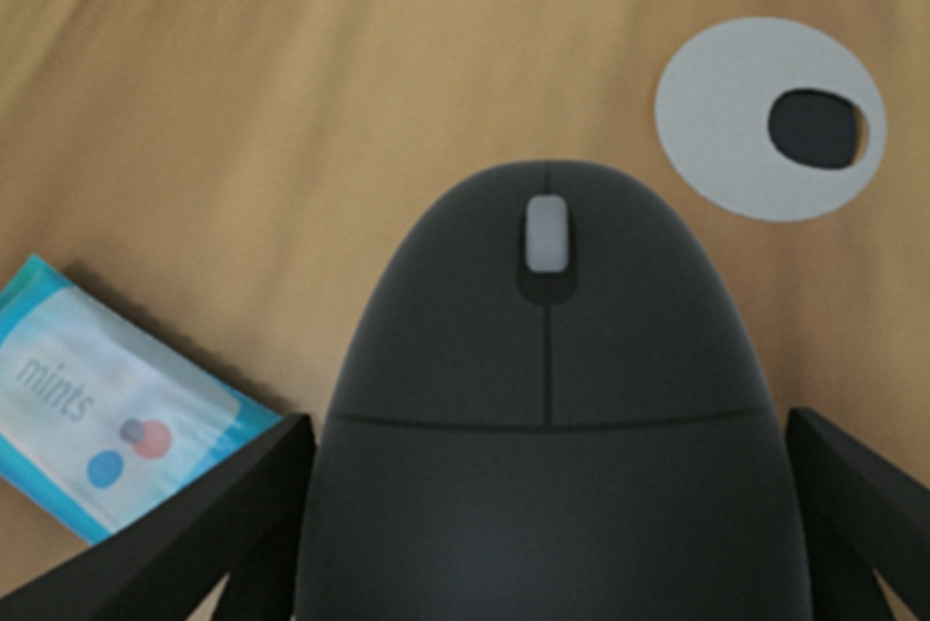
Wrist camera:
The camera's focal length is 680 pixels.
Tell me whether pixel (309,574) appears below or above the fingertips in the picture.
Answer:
Below
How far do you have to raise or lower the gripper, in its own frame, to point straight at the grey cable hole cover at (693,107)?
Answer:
1.6 centimetres up
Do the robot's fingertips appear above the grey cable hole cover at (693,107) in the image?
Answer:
No
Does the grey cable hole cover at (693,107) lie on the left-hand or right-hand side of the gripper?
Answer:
Right
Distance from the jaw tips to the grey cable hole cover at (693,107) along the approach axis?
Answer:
Around 12.0 centimetres
